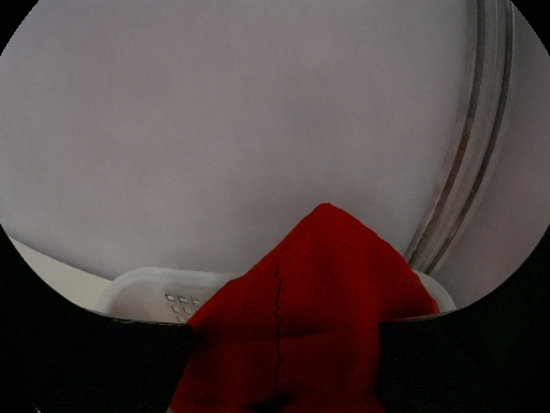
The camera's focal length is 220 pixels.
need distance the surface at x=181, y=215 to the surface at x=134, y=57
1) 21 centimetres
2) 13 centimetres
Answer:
2
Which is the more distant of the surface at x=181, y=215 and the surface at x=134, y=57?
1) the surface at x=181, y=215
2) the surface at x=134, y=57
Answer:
1
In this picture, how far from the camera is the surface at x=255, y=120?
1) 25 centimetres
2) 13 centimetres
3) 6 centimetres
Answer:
2
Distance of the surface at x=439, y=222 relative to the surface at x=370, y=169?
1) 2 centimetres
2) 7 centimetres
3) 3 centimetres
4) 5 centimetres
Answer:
2
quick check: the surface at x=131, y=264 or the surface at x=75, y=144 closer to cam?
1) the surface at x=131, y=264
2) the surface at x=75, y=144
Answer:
2
